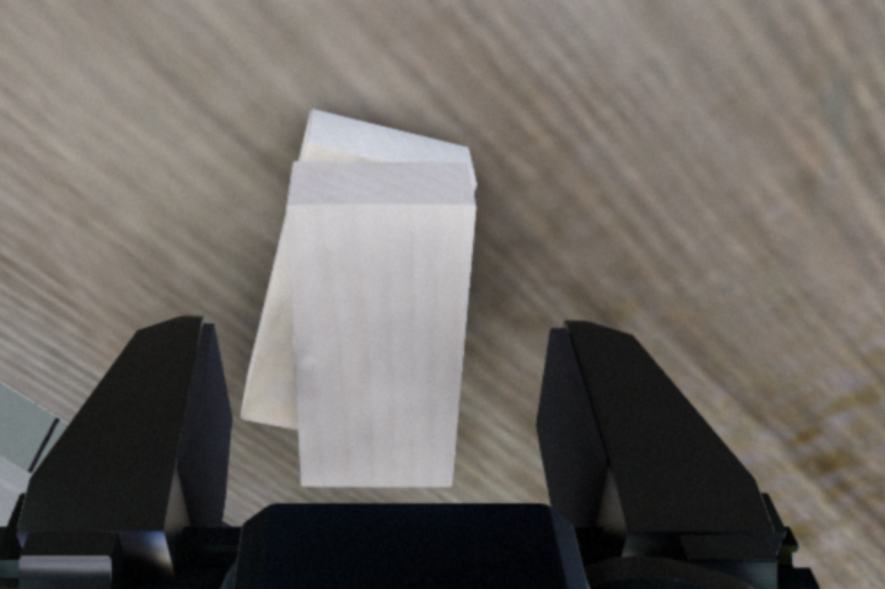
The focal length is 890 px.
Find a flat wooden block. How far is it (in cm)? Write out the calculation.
Location: (367, 402)
Edge pixels: (293, 324), (465, 324)
Size in pixels = 465 - 293 = 172 px
Real size ≈ 2.8 cm
Distance from the camera = focal length · real size / size in pixels = 890 · 2.8 / 172 = 14.5 cm
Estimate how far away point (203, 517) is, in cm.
12.2
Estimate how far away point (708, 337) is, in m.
0.18
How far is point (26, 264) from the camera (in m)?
0.17
